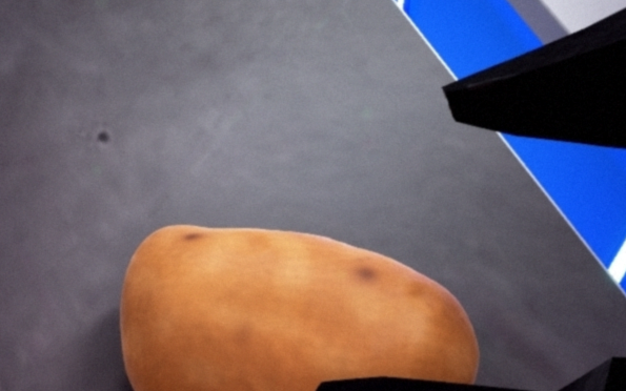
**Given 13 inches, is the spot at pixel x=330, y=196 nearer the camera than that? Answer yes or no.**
no

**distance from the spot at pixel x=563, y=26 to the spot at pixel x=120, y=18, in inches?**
approximately 6.2 inches

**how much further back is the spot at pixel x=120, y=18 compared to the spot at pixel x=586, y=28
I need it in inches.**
approximately 5.8 inches

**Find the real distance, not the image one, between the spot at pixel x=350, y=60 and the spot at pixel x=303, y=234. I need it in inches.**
approximately 5.1 inches

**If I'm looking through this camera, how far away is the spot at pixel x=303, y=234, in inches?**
approximately 14.2 inches

